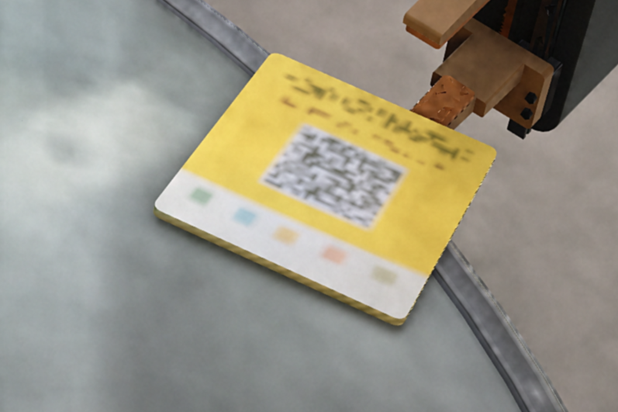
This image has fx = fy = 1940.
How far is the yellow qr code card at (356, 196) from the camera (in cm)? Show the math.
True size ≈ 7.8 cm
Edge pixels: (210, 130), (450, 239)
Size in the image = sqrt((450 - 210)^2 + (239 - 130)^2) = 264 px
Depth = focal length * true size / size in the image = 1940 * 7.8 / 264 = 57.3 cm
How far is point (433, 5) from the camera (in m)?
0.571
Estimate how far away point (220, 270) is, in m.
0.535
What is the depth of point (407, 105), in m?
1.753
